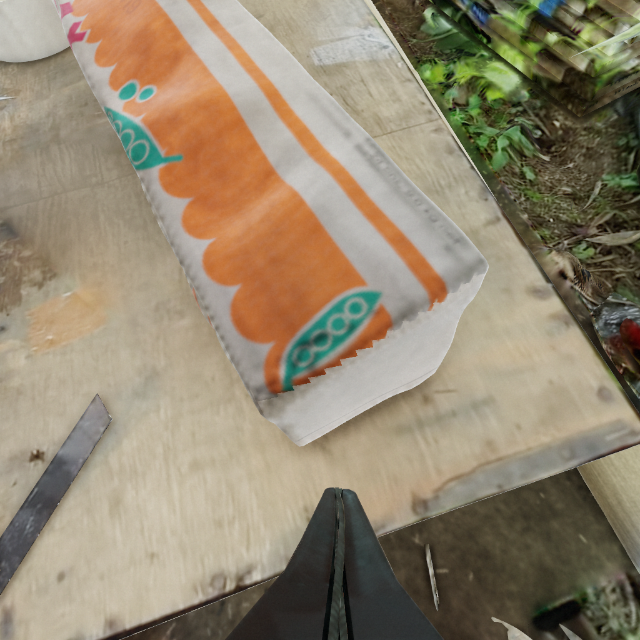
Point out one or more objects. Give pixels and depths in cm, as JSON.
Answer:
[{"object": "metal blade", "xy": [12, 537], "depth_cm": 20.3}]

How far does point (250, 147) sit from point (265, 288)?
67 millimetres

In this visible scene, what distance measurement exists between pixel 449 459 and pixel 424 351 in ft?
0.245

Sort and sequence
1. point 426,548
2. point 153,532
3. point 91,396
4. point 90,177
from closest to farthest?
point 153,532
point 91,396
point 90,177
point 426,548

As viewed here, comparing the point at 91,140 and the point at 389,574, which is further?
the point at 91,140

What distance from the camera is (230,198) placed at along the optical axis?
16.3 centimetres

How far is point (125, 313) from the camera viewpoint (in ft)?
0.842

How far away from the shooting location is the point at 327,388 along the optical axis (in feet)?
0.448

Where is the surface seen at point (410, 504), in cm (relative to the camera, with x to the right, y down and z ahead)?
(4.6, 9.3, 20.1)

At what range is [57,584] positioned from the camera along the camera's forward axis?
0.195m

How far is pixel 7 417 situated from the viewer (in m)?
0.232

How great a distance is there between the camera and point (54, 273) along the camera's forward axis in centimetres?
27.3

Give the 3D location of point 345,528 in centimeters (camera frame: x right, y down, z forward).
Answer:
(0.5, 3.9, 7.6)

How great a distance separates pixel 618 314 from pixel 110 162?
56.0 centimetres

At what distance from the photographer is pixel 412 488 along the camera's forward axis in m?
0.204

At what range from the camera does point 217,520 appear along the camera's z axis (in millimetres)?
203

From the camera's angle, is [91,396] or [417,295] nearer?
[417,295]

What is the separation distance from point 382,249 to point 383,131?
0.223 meters
